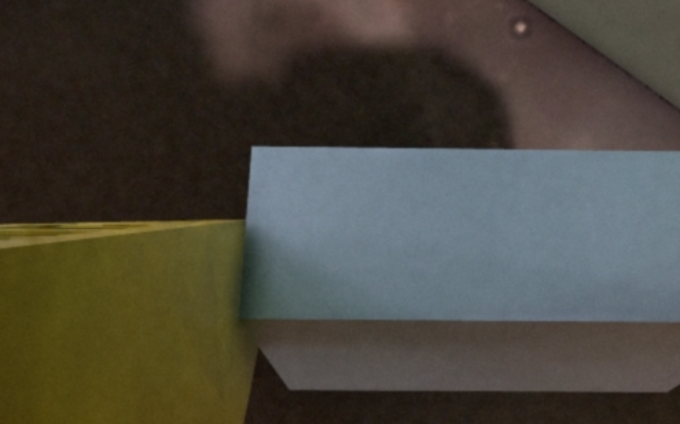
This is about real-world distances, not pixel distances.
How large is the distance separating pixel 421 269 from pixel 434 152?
0.046 feet

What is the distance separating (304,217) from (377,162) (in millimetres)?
10

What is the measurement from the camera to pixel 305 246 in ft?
0.274

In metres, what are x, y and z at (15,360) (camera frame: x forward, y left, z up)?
(0.036, 0.015, -0.007)

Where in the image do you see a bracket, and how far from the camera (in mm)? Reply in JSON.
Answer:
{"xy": [386, 308], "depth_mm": 80}

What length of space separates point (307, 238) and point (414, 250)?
0.012 metres

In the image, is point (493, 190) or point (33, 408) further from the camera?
point (493, 190)

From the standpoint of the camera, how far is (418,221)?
0.276 feet

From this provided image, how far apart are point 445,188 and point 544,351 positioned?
0.024 metres

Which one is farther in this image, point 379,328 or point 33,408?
point 379,328

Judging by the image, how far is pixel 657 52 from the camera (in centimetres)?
14.7

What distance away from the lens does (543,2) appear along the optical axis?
6.21 inches

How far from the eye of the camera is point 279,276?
82 mm

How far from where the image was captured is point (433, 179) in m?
0.086

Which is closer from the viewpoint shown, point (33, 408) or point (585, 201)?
point (33, 408)

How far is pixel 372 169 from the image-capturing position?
0.087 meters

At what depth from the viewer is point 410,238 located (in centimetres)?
8.3

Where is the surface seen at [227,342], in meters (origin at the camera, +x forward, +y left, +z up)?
(0.077, 0.011, -0.013)
